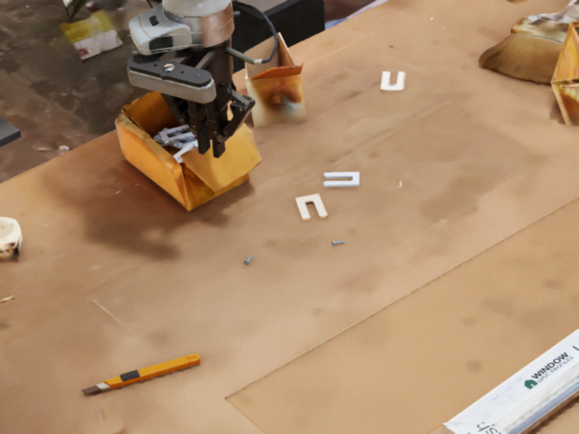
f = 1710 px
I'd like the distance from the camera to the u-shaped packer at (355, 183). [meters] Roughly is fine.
2.4
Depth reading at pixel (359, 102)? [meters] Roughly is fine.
2.6
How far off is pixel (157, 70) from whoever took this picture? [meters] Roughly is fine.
2.2
